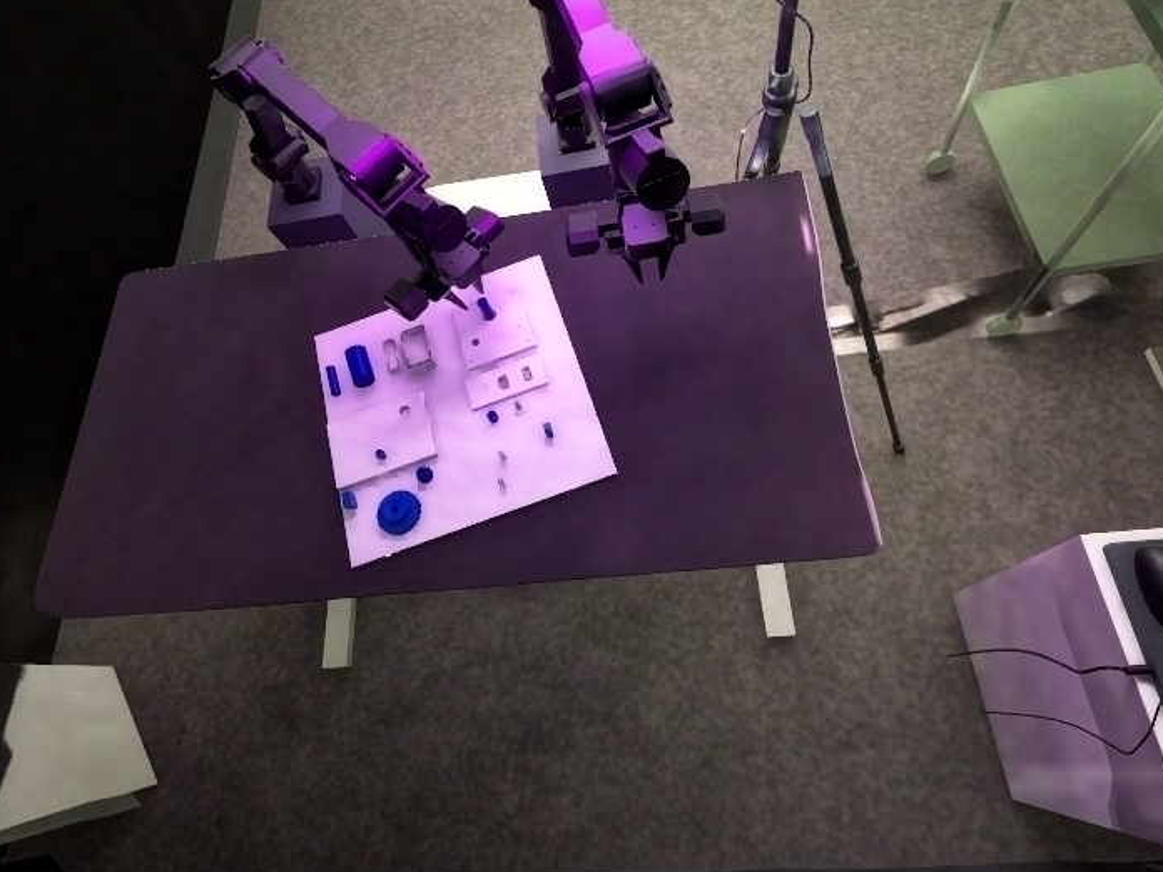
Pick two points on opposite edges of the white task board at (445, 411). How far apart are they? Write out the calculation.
True size ≈ 38.0 cm
Edge pixels: (330, 453), (577, 364)
Size in pixels = √((577 − 330)² + (453 − 364)²) = 263 px
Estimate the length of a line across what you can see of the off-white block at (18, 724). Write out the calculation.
True size ≈ 35.4 cm
Edge pixels: (0, 663), (46, 815)
Size in pixels = √((46 − 0)² + (815 − 663)²) = 159 px
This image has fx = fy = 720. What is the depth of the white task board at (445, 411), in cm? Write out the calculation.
Distance = focal length × true size / size in pixels = 720 × 38.0 / 263 = 104.0 cm
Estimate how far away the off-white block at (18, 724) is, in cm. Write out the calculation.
Distance = focal length × true size / size in pixels = 720 × 35.4 / 159 = 160.3 cm
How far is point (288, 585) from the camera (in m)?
0.992
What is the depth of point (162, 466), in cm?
110.8
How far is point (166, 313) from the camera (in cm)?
123.7
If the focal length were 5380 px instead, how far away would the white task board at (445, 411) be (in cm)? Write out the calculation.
Distance = focal length × true size / size in pixels = 5380 × 38.0 / 263 = 777.3 cm
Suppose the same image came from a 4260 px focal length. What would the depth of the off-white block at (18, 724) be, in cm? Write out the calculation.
Distance = focal length × true size / size in pixels = 4260 × 35.4 / 159 = 948.5 cm
